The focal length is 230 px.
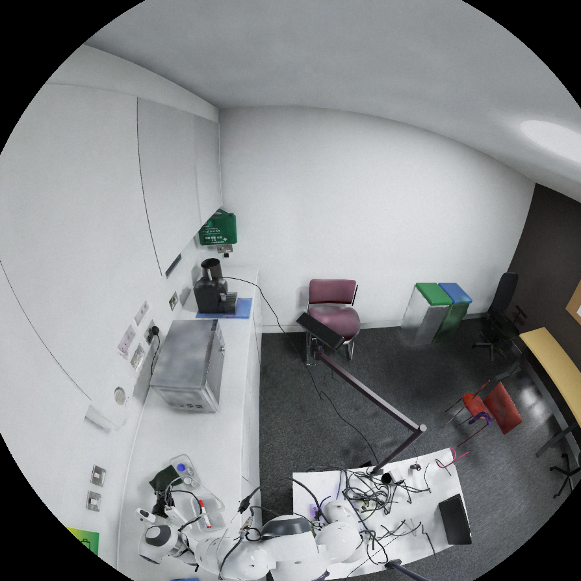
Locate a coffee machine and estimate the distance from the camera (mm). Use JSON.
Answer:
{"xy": [206, 290], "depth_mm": 1531}

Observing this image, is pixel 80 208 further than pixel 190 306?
No

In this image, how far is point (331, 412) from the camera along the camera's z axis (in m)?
1.886

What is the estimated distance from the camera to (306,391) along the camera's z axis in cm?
208.4

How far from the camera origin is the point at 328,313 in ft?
7.464

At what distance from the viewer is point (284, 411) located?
190.6 cm

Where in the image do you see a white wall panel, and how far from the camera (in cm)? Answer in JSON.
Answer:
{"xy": [69, 212], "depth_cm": 33.8}

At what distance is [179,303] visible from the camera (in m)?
1.636

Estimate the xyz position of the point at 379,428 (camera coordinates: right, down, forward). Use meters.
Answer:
(0.786, 1.250, 1.706)

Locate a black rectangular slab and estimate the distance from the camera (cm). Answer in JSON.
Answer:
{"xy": [448, 505], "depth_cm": 54.0}

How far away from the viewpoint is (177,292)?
5.266ft

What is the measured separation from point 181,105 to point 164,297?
3.868 ft

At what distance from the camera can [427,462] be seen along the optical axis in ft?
2.729

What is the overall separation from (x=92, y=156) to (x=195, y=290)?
1214 millimetres

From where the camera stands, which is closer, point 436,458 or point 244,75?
point 244,75

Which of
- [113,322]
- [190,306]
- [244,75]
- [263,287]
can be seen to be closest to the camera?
[113,322]

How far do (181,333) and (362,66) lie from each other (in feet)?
4.949

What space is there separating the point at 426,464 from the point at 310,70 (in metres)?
2.006

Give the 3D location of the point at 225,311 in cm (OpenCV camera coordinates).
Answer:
(-48.2, 15.4, 164.5)

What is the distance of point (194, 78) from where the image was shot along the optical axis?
667 millimetres

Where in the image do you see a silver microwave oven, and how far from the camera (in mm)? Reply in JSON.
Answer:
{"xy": [200, 360], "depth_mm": 987}
